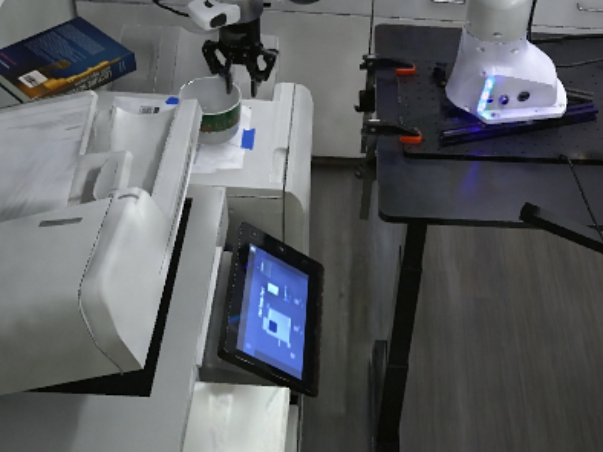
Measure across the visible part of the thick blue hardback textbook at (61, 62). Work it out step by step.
Physical size ≈ 24.6 cm
Edges: (1, 88), (114, 41)
Size in the image = sqrt((114 - 1)^2 + (88 - 41)^2) = 122 px
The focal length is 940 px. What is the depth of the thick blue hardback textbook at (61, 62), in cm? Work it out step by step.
Distance from the camera = focal length * physical size / size in the image = 940 * 24.6 / 122 = 189.5 cm
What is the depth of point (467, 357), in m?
2.751
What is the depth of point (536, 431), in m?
2.583
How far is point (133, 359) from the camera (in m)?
1.183
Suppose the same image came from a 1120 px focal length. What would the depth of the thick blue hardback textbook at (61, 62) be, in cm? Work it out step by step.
Distance from the camera = focal length * physical size / size in the image = 1120 * 24.6 / 122 = 225.8 cm
